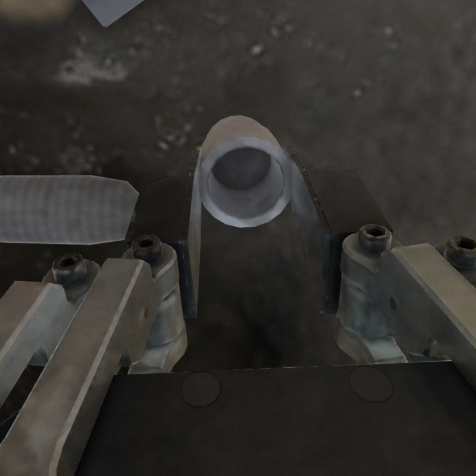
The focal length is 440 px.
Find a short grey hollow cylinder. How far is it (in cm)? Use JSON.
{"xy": [226, 176], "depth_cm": 14.4}
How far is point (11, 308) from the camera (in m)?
0.058
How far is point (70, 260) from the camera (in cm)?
7.4
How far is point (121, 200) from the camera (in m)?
0.195
